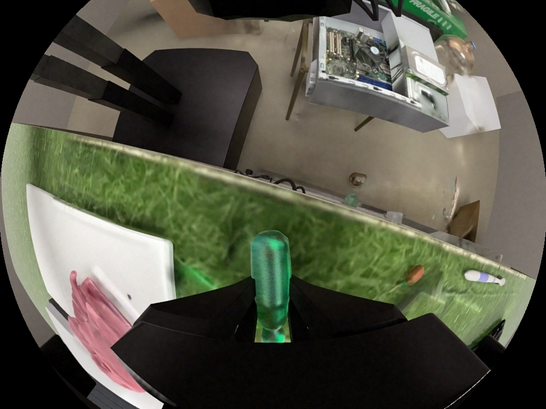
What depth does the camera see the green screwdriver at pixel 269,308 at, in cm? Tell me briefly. Approximately 8.5 cm.
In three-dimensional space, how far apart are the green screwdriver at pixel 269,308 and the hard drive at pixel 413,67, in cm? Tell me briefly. Close to 51.5 cm.
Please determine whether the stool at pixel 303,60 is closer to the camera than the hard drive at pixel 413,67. No
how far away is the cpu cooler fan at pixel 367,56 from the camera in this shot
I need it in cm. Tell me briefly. The cpu cooler fan at pixel 367,56 sits about 32.1 cm away.
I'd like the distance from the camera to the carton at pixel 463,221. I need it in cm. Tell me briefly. It's 75.3 cm away.
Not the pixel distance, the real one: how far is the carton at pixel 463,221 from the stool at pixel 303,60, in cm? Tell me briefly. Somewhere around 127.0 cm.
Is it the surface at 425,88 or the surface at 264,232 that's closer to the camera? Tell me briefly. It looks like the surface at 264,232 is nearer.
